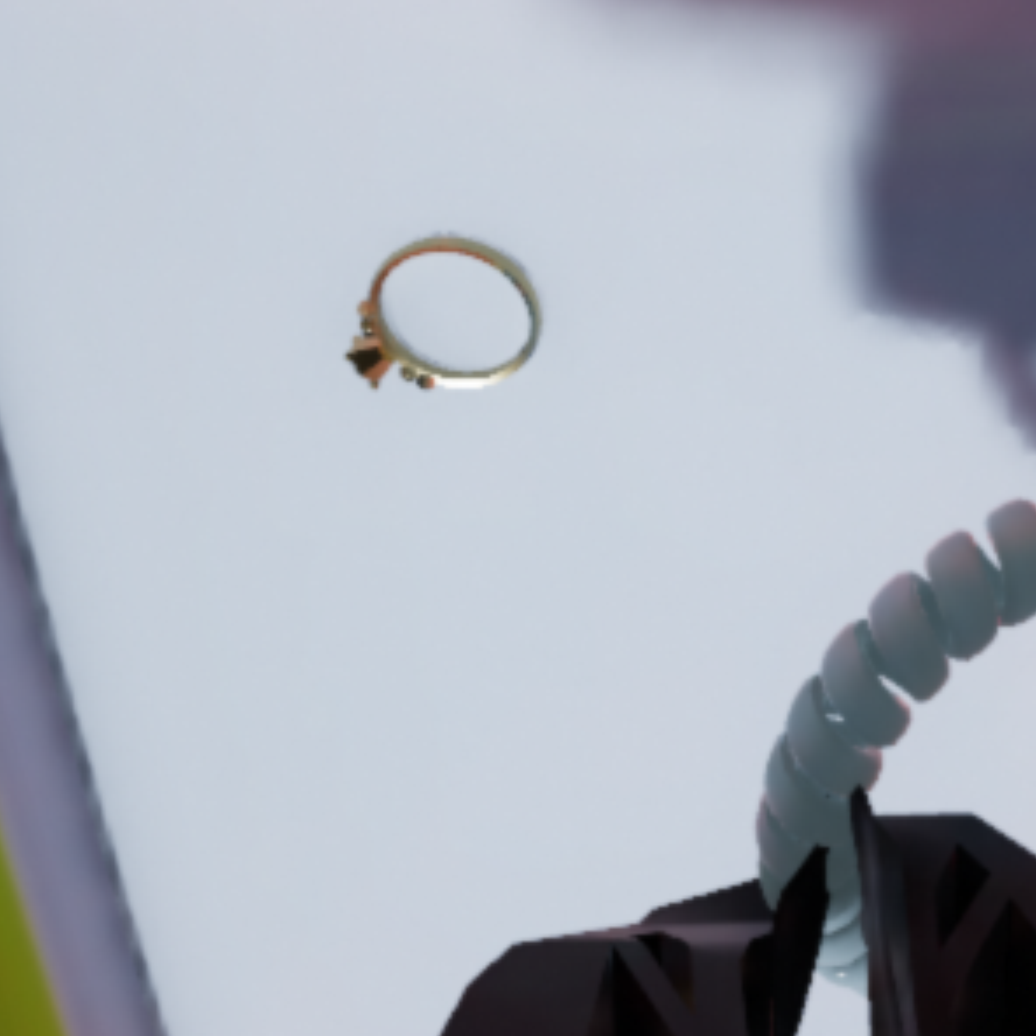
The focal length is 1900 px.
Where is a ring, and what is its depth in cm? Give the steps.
Location: (372, 362)
Edges: (357, 308), (542, 319)
Apparent span = √((542 − 357)² + (319 − 308)²) = 185 px
Physical span ≈ 2.1 cm
Depth = focal length × physical span / apparent span = 1900 × 2.1 / 185 = 21.6 cm
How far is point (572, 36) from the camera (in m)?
0.193
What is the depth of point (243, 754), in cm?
26.3
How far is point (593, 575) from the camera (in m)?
0.237
